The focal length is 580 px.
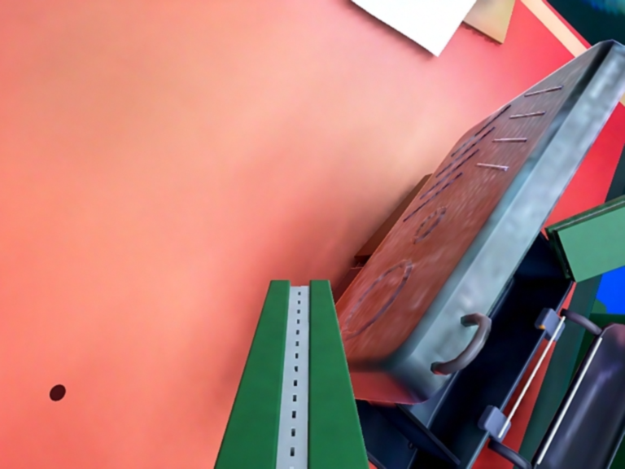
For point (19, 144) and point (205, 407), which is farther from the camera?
point (205, 407)

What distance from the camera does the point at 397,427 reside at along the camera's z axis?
0.239 metres

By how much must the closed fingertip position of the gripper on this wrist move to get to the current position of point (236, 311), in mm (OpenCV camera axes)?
(-27, 7, 85)

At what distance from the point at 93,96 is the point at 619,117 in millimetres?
295

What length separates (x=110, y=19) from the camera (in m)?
0.212

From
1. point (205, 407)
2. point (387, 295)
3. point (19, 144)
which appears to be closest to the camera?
point (387, 295)

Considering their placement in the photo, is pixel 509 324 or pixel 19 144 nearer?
pixel 19 144

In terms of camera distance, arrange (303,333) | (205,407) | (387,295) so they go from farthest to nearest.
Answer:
(205,407) > (387,295) > (303,333)

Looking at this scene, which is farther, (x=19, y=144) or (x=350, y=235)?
(x=350, y=235)

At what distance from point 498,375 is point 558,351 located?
7.9 cm

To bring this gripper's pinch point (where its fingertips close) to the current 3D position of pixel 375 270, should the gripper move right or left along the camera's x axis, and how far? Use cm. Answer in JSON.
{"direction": "right", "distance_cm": 2.3}

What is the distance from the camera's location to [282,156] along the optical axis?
240 millimetres

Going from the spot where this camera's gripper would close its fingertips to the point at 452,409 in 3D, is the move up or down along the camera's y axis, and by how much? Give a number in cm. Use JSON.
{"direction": "down", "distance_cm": 5.3}

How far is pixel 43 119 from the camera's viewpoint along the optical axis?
19.9 centimetres

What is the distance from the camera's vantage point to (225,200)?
22.7cm

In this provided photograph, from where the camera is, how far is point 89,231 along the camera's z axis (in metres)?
0.203

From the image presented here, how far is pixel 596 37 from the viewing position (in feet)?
1.120

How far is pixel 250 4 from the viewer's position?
23.9 centimetres

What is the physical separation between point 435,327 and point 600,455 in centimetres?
15.7

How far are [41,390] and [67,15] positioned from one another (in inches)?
5.12

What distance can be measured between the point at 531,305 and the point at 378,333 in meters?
0.149

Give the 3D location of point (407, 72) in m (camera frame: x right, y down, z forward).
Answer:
(0.045, -0.076, 0.273)

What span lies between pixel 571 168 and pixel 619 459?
0.339 meters

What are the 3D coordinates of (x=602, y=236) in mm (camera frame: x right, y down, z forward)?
(118, 1, 235)

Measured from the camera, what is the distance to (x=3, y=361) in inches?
7.40

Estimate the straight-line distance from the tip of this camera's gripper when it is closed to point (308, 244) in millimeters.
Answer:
104

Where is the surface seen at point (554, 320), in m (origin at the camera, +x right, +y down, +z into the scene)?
(0.104, 0.037, 0.250)
